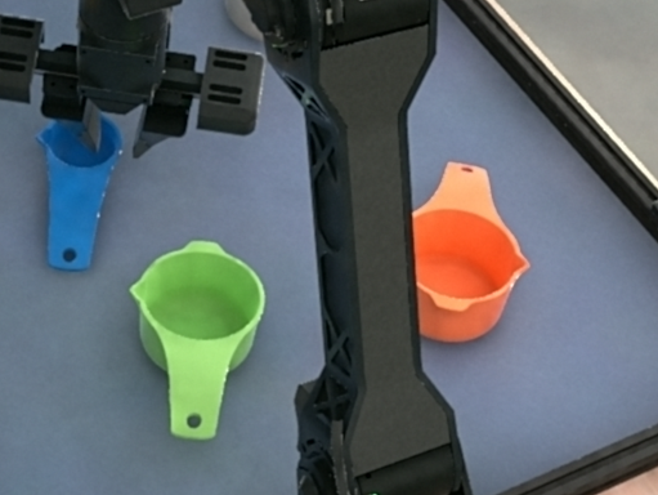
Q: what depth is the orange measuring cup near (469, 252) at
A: 128 cm
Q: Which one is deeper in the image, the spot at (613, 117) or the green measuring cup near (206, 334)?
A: The spot at (613, 117)
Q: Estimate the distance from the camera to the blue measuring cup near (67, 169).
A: 127 cm
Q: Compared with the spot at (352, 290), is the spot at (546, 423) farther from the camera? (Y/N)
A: Y
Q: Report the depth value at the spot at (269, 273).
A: 126 cm
